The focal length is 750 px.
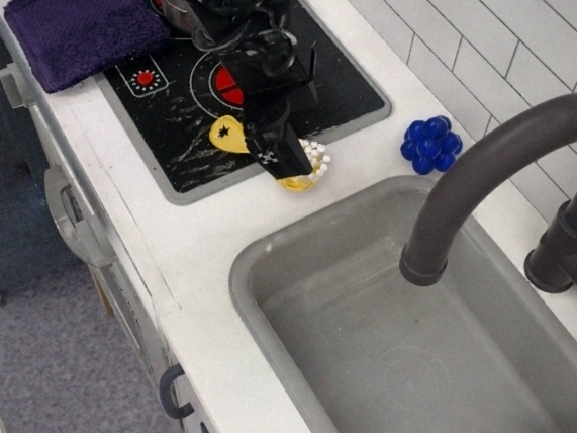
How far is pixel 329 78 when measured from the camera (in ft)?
2.00

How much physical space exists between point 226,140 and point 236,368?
18.0 cm

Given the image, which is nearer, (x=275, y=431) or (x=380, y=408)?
(x=275, y=431)

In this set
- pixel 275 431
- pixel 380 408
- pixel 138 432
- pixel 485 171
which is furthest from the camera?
pixel 138 432

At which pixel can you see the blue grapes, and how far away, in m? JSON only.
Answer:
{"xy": [429, 150], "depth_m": 0.545}

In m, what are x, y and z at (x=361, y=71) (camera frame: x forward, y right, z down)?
(0.614, 0.060, -0.119)

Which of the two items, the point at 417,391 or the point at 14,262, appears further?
the point at 14,262

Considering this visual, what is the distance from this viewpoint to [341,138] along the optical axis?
0.58 m

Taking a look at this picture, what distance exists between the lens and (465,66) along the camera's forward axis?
1.817ft

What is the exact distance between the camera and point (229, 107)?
586 millimetres

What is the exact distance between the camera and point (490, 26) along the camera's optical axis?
1.672ft

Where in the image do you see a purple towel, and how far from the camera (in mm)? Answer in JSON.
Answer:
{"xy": [77, 47], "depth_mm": 595}

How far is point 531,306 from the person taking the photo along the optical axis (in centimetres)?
49.7

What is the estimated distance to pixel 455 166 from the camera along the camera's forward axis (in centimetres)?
36.3

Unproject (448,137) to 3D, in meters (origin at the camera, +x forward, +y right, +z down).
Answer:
(0.548, 0.118, -0.059)

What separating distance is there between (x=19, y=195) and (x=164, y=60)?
0.53 m

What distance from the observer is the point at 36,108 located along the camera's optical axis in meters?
0.73

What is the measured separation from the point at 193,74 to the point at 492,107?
0.24 meters

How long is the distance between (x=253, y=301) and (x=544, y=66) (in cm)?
24.4
